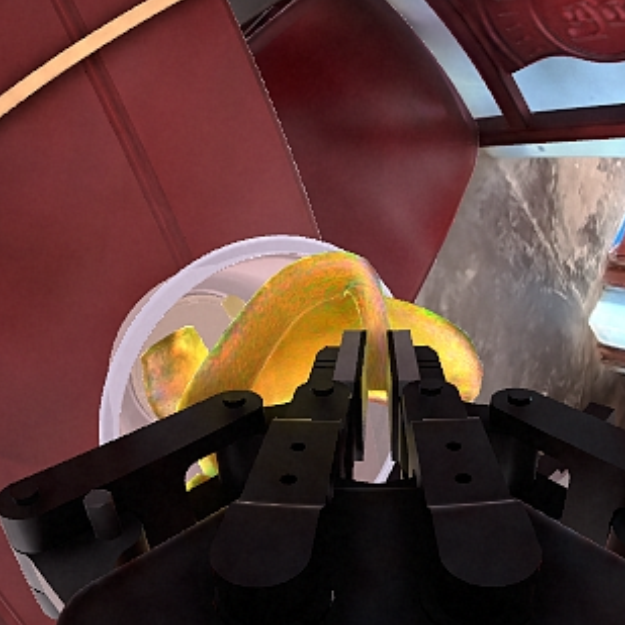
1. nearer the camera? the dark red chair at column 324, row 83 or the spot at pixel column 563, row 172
The dark red chair at column 324, row 83
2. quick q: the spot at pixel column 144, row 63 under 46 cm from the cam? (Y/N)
Y
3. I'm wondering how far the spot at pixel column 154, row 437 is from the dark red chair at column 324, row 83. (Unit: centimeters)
About 59.2 cm
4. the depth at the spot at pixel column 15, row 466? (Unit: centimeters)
About 19.9 cm
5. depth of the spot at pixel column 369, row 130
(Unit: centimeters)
About 65.5 cm
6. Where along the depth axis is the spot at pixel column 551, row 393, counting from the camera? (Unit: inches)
About 71.4 in
